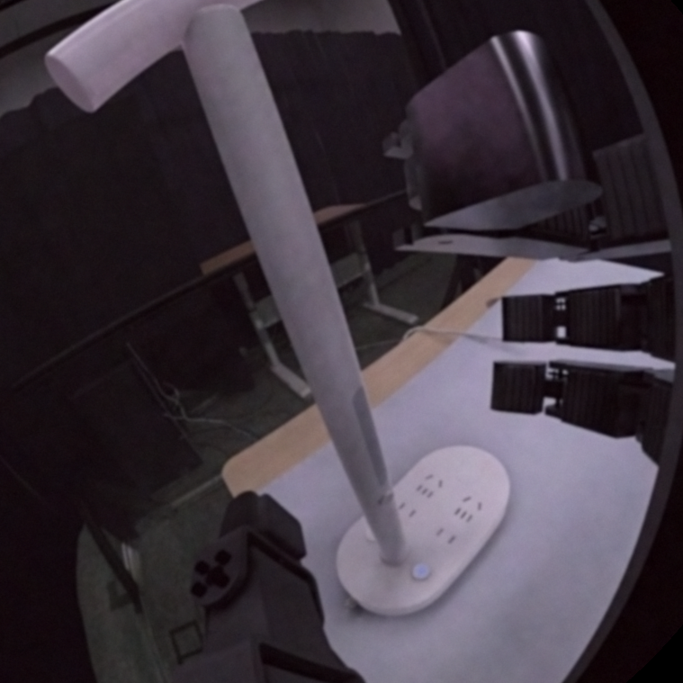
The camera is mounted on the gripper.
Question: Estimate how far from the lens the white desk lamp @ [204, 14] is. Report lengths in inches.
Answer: 2.1 in.

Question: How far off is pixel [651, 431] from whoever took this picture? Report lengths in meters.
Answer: 0.066 m.

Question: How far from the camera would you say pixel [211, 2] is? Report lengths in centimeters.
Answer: 5.4 cm.

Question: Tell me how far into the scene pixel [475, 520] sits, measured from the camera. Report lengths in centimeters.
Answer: 23.3 cm.

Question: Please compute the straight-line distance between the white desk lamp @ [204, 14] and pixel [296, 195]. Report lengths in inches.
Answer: 2.5 in.

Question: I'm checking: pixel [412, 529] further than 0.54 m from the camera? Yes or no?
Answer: No.

